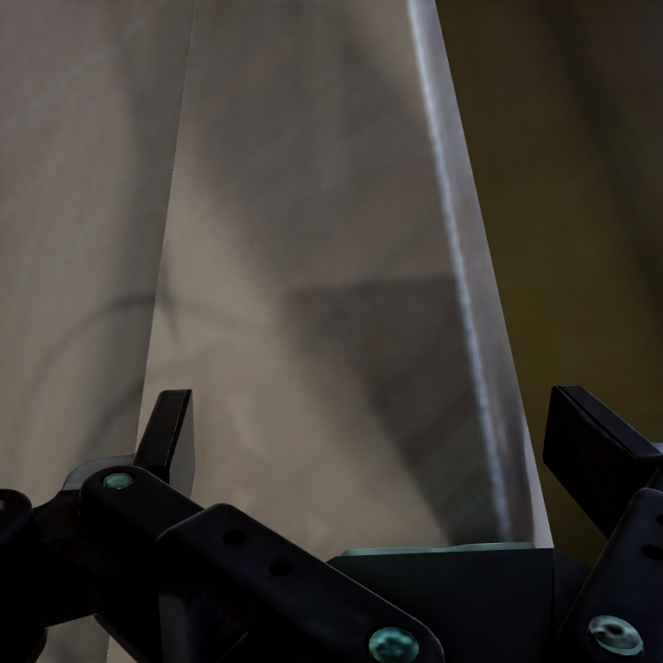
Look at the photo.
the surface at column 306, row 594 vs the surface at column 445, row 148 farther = The surface at column 445, row 148
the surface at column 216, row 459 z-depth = 163mm
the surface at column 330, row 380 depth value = 155mm
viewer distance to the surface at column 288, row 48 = 237mm
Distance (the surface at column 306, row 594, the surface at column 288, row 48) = 206mm
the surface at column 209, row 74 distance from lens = 260mm
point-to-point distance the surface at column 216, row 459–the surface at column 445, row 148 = 103mm
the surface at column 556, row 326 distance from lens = 563mm
